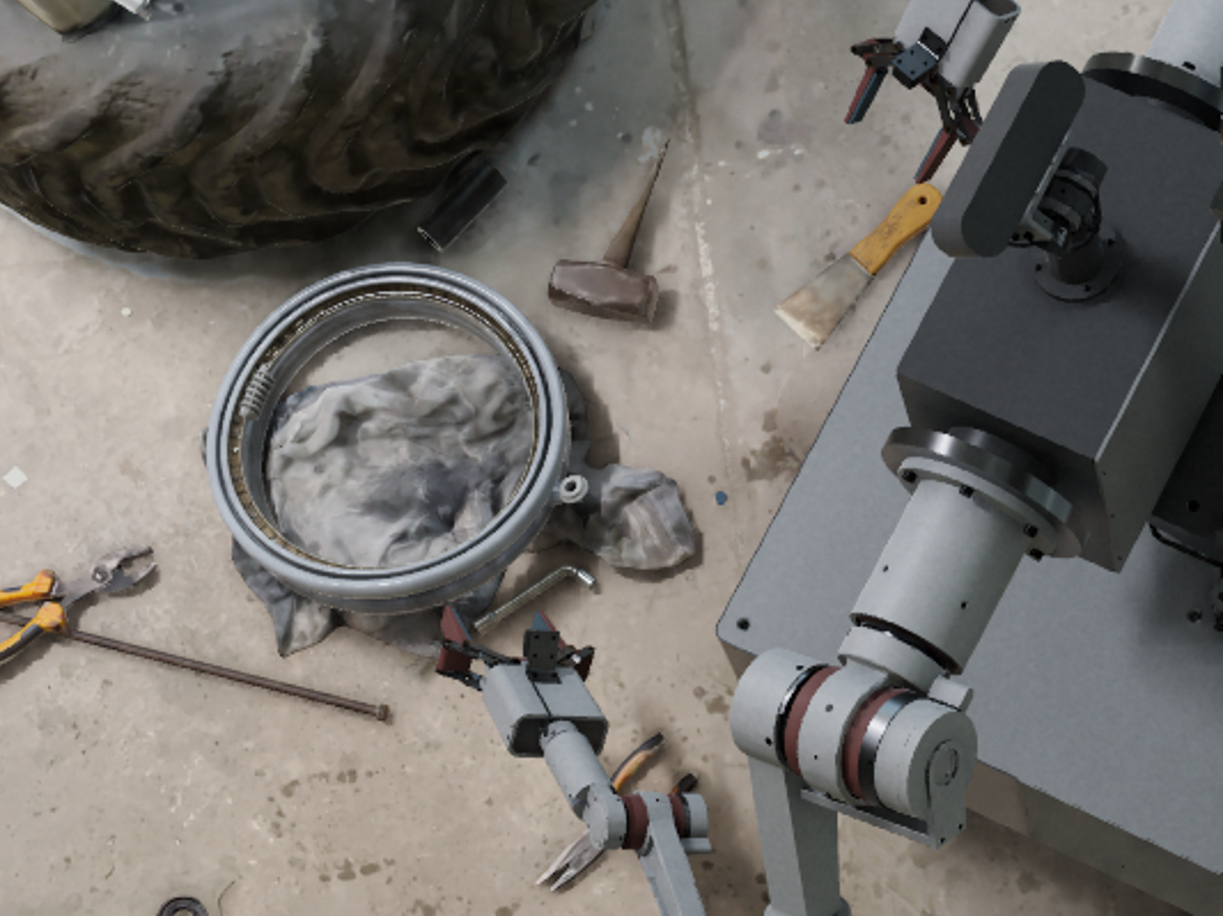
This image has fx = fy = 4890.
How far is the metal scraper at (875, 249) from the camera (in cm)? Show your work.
Real size: about 18.4 cm
Edge pixels: (795, 330), (936, 189)
Size in the image = sqrt((936 - 795)^2 + (330 - 189)^2) = 199 px
Depth = focal length * real size / size in the image = 4890 * 18.4 / 199 = 452.1 cm
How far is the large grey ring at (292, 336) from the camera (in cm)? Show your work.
Real size: about 33.4 cm
Edge pixels: (257, 560), (525, 316)
Size in the image = sqrt((525 - 257)^2 + (560 - 316)^2) = 362 px
Depth = focal length * real size / size in the image = 4890 * 33.4 / 362 = 451.2 cm
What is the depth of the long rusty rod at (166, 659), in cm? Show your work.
Real size: about 33.8 cm
Edge pixels: (46, 631), (387, 713)
Size in the image = sqrt((387 - 46)^2 + (713 - 631)^2) = 351 px
Depth = focal length * real size / size in the image = 4890 * 33.8 / 351 = 470.9 cm
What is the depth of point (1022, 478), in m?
3.564
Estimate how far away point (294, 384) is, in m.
4.588
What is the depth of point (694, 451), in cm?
449.5
